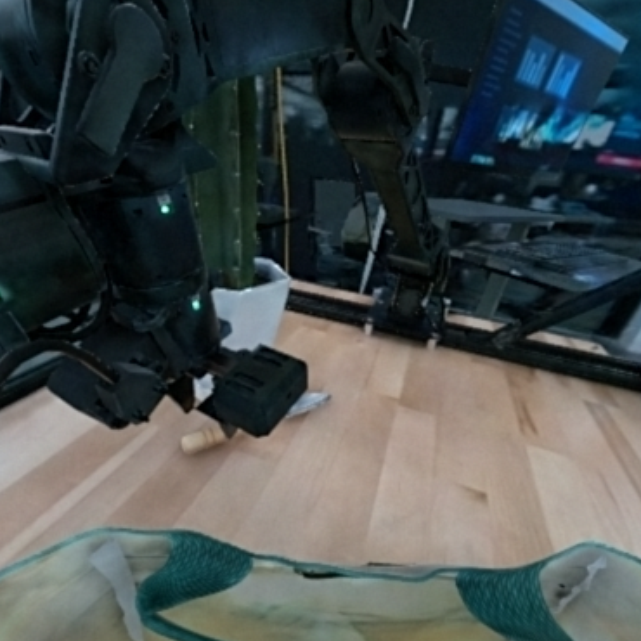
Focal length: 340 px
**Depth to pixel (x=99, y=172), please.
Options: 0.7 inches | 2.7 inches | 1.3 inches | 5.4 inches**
5.4 inches

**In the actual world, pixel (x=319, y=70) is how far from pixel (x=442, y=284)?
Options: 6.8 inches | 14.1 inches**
14.1 inches

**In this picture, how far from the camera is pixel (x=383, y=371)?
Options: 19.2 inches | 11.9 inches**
19.2 inches

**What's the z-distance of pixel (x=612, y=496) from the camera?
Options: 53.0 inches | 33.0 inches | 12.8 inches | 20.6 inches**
12.8 inches

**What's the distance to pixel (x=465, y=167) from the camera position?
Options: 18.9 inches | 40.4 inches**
40.4 inches

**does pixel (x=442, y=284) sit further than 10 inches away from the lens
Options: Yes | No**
Yes

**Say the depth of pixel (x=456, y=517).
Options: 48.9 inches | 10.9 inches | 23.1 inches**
10.9 inches

